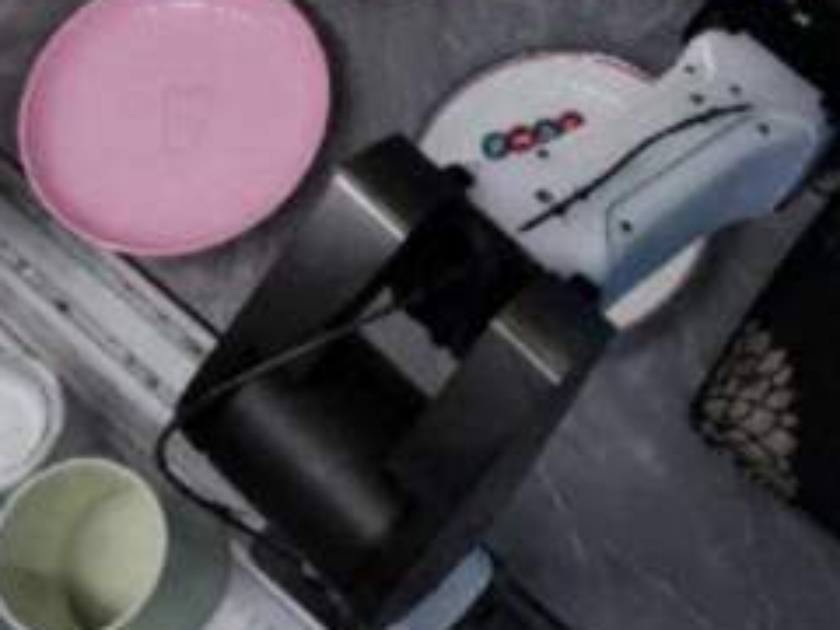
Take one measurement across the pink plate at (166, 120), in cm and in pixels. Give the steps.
Actual size ≈ 19.6 cm
Edges: (21, 112), (329, 112)
Size in the image = 329 - 21 = 308 px
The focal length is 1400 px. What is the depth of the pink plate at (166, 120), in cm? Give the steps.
Depth = focal length · actual size / size in the image = 1400 · 19.6 / 308 = 89.1 cm
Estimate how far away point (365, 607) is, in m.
0.406
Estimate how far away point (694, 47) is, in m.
0.538
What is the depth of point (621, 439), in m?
0.825
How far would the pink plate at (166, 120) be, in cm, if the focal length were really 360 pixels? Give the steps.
Depth = focal length · actual size / size in the image = 360 · 19.6 / 308 = 22.9 cm
